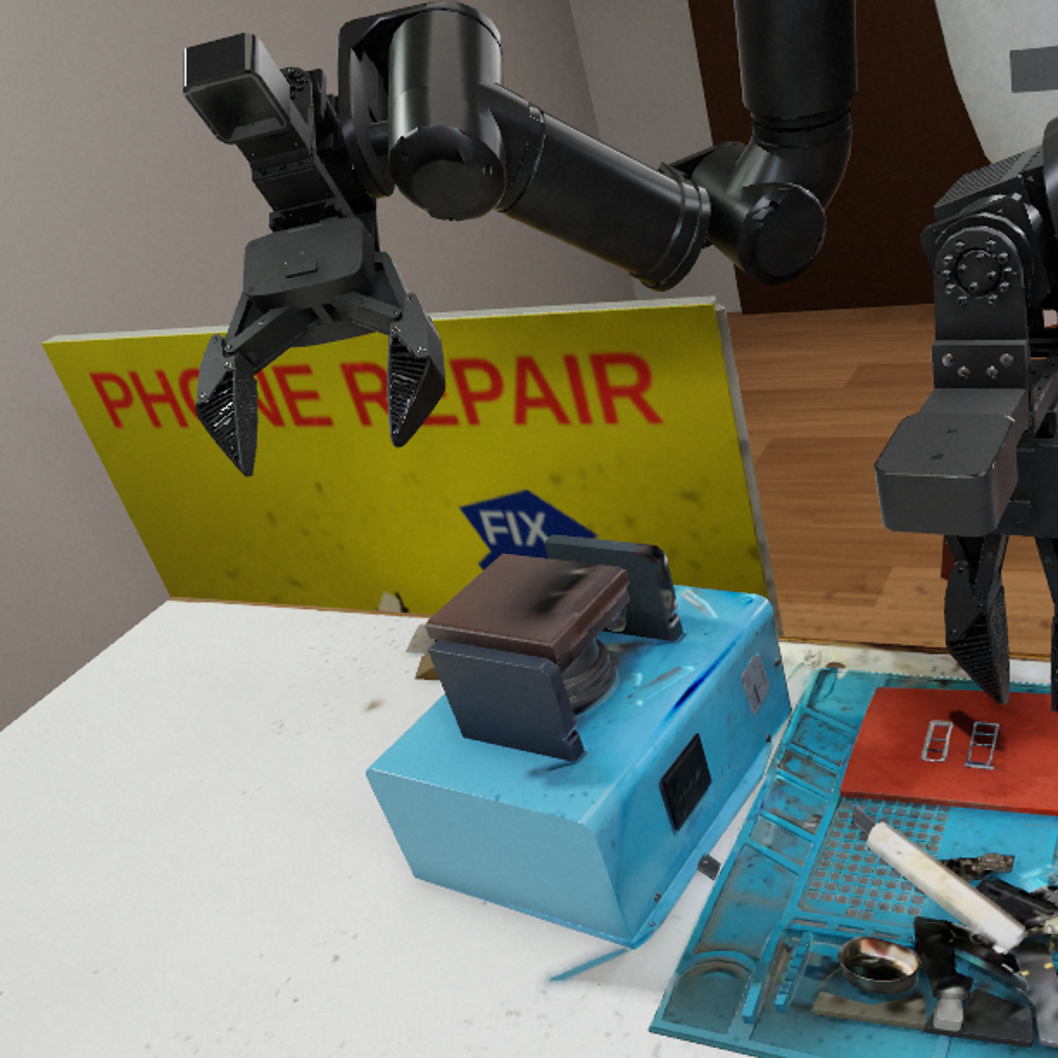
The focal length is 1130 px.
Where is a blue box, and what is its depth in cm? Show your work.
Position in the image: (598, 777)
Edges: (510, 909), (657, 547)
Size in pixels = √((657 - 510)² + (909 - 547)²) = 391 px
True size ≈ 22.2 cm
Depth = focal length × true size / size in pixels = 1130 × 22.2 / 391 = 64.2 cm
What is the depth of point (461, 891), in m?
0.67
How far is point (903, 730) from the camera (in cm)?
69.8
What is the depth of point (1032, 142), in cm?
70.3
